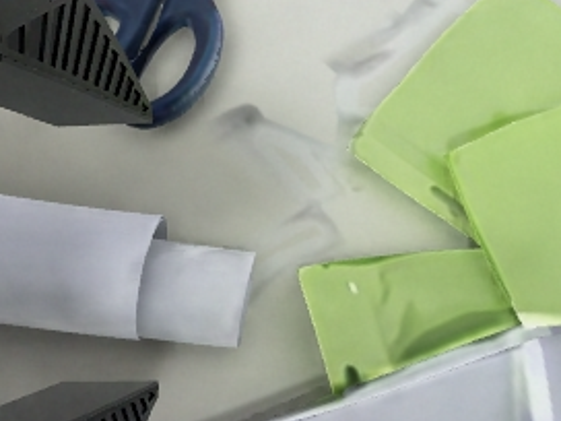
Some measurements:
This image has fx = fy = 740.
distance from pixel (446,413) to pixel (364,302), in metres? Around 0.056 metres
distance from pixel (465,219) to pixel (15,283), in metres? Around 0.189 metres
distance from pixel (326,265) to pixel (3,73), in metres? Around 0.176 metres
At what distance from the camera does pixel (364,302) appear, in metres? Around 0.302 metres
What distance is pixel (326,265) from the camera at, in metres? Around 0.305 metres
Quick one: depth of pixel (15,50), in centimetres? Around 14.9 centimetres
